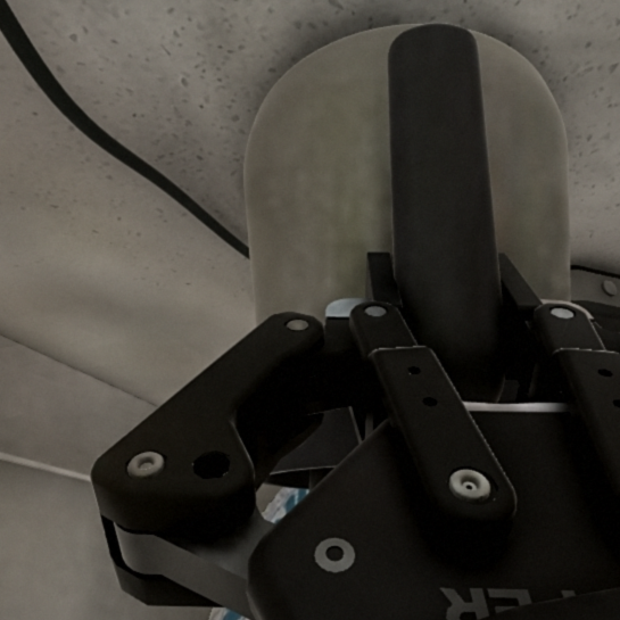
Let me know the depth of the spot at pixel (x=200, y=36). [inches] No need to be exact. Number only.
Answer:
10
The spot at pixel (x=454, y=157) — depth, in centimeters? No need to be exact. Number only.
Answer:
15
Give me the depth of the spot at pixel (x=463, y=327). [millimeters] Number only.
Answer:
132
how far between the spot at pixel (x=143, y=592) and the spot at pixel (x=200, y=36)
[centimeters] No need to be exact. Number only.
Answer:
23
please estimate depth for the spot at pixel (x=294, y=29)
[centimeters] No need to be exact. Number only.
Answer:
24
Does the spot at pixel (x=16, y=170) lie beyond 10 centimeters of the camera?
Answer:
Yes
